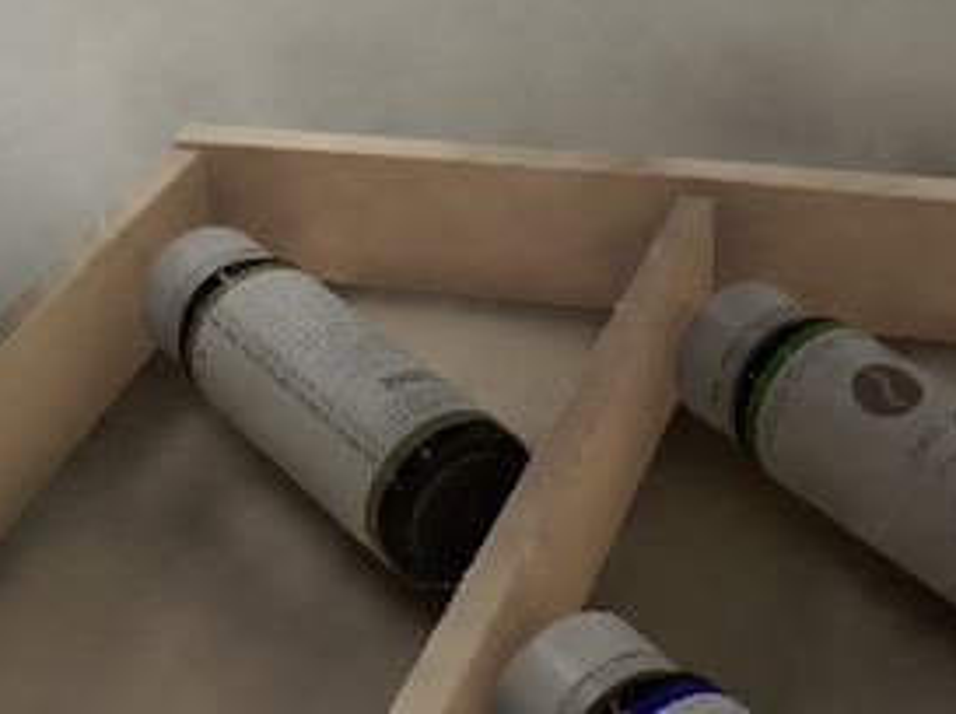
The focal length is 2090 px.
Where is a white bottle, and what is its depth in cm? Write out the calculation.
Pixel: (274, 323)
Edge pixels: (287, 475), (395, 340)
Apparent size = √((395 - 287)² + (475 - 340)²) = 173 px
Actual size ≈ 2.4 cm
Distance = focal length · actual size / apparent size = 2090 · 2.4 / 173 = 29.0 cm
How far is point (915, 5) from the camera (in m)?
0.447
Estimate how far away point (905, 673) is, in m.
0.265
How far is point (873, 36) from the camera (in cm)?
43.4
